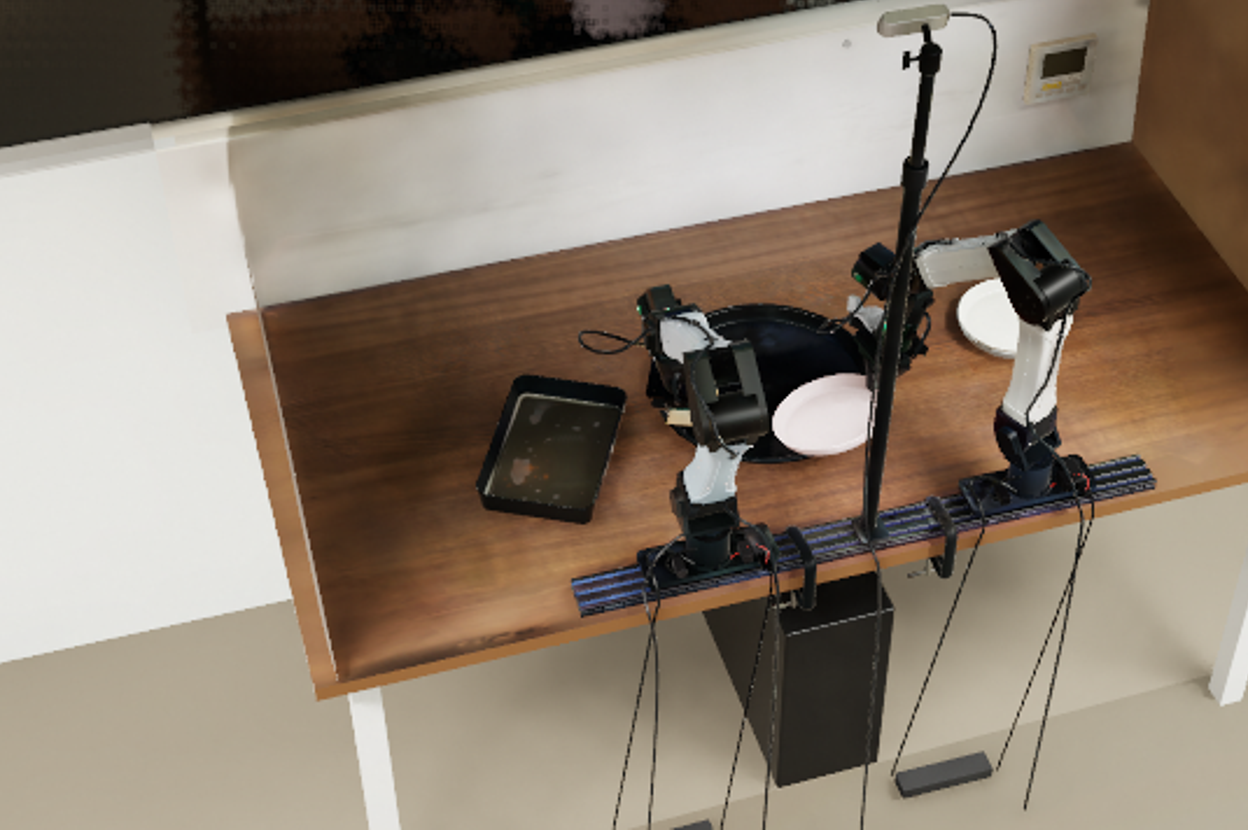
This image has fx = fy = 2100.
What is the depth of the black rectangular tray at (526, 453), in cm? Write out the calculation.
True span ≈ 18.4 cm
Opposite edges: (495, 431), (608, 465)
Apparent span = sqrt((608 - 495)^2 + (465 - 431)^2) = 118 px
Depth = focal length * true span / apparent span = 2100 * 18.4 / 118 = 327.5 cm
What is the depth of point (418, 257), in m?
3.54
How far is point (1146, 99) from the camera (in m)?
3.73
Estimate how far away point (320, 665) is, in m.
2.95
